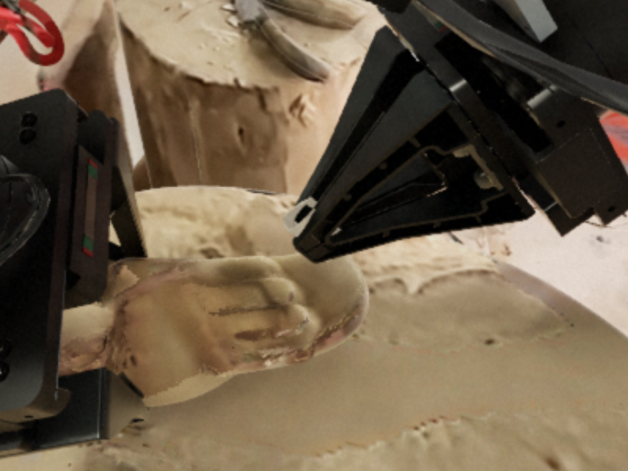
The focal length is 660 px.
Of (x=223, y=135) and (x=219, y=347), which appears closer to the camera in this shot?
(x=219, y=347)

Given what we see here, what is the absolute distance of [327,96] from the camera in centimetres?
63.1

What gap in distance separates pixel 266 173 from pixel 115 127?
1.459 feet

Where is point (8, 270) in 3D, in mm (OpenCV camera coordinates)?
(-82, 9, 177)

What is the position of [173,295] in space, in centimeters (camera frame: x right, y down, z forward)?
(-5.4, 2.3, 25.4)

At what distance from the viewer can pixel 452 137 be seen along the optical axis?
0.687 feet

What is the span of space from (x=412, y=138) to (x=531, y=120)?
0.049 meters

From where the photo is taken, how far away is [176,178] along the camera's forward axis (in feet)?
2.449

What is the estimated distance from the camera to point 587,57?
0.649ft

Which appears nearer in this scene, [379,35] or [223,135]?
[379,35]

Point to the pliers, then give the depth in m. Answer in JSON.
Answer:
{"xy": [341, 10], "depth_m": 0.654}

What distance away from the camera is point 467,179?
0.237 meters

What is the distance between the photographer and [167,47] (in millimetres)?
641

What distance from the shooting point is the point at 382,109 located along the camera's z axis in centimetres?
22.9

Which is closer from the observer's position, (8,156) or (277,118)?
(8,156)

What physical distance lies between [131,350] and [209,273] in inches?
1.71

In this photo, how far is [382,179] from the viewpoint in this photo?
0.221m
